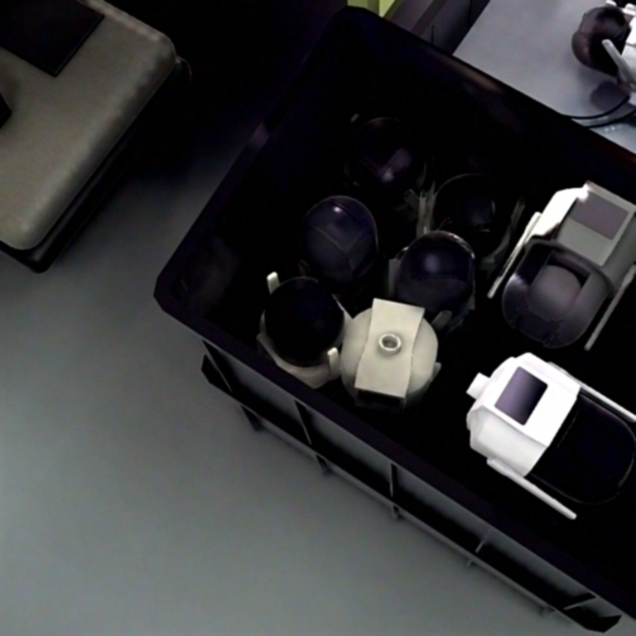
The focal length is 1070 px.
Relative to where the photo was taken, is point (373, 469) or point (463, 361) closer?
point (463, 361)

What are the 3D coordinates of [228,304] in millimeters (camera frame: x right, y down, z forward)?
(-131, -20, 1562)

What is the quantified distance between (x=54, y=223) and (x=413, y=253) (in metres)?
0.730

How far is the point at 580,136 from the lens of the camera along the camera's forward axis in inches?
53.66

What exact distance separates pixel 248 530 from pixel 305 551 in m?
0.105

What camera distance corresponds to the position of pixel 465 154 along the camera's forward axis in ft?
5.129

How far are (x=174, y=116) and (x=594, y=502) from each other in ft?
3.935

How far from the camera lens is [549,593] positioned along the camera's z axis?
5.006ft

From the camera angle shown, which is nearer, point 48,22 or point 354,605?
point 354,605

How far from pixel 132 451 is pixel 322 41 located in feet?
2.704

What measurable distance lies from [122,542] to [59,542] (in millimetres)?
109

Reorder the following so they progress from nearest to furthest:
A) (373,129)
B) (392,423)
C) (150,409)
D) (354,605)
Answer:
(373,129)
(392,423)
(354,605)
(150,409)

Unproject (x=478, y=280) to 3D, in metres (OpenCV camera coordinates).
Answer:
(0.243, -0.057, 1.629)

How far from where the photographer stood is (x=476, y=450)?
1295mm

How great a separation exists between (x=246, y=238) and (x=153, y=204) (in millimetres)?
589

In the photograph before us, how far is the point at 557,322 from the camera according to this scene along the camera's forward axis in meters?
1.286

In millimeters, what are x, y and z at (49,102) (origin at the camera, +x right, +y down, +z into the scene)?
(-471, -378, 1881)

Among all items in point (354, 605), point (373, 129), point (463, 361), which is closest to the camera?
point (463, 361)

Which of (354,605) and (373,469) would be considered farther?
(354,605)

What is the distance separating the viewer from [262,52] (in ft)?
6.978

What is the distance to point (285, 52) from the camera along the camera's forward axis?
212.5 centimetres

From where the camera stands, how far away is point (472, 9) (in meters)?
1.966

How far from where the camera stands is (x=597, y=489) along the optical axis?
1.228m
